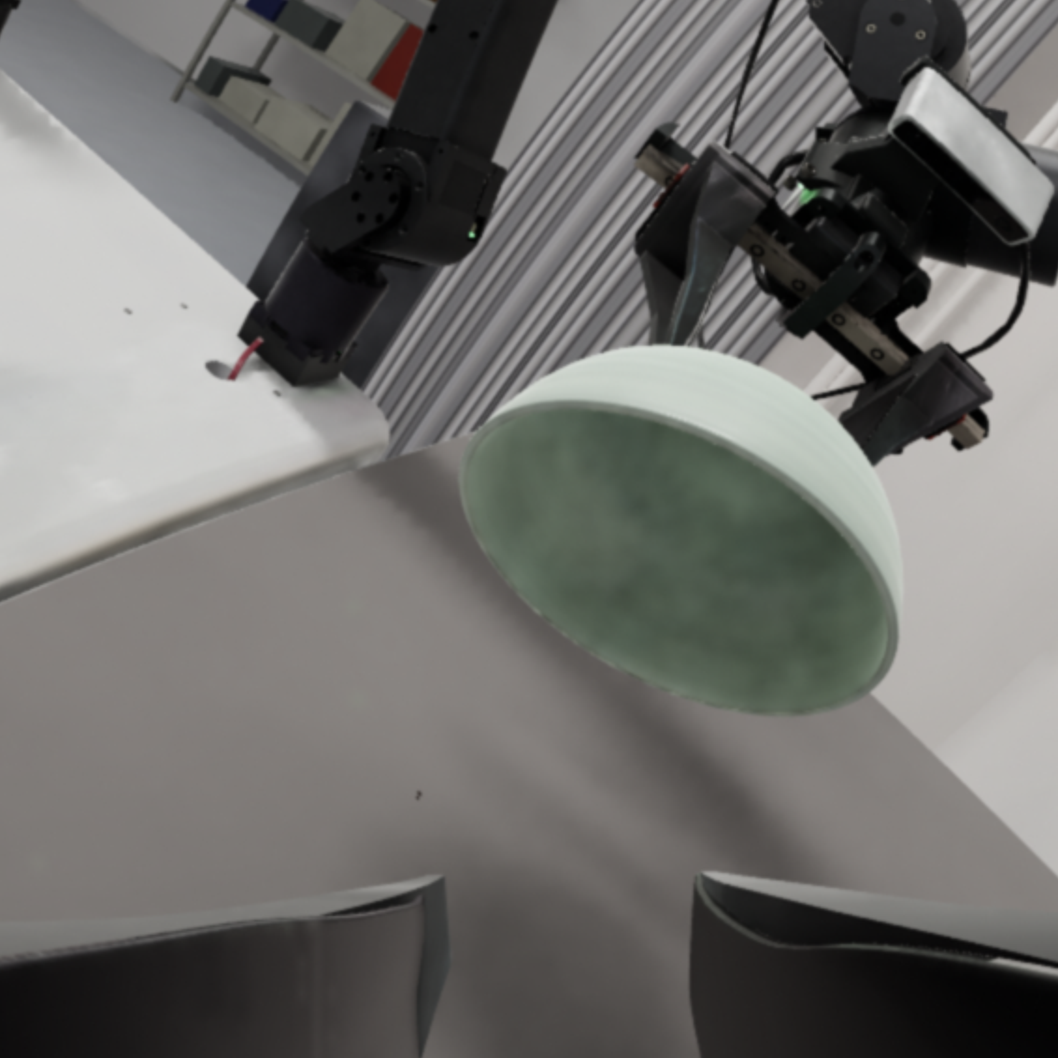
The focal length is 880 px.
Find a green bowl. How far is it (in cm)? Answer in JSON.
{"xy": [617, 514], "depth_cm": 30.4}
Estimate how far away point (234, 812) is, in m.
0.270
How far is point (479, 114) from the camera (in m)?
0.420
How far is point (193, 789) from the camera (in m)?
0.265
